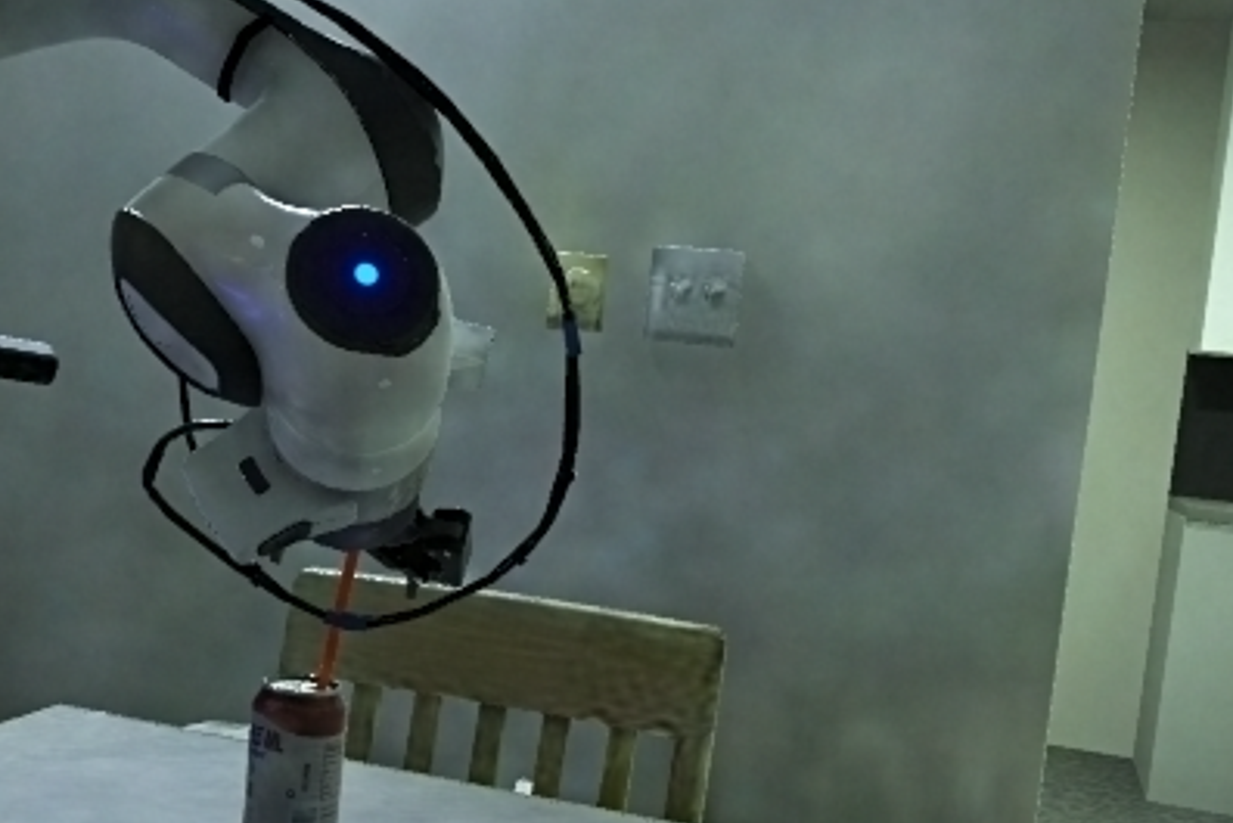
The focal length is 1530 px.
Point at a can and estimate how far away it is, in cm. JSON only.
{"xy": [281, 712], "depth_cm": 103.0}
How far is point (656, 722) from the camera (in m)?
1.35
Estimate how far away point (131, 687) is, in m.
2.36
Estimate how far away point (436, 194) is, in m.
0.77
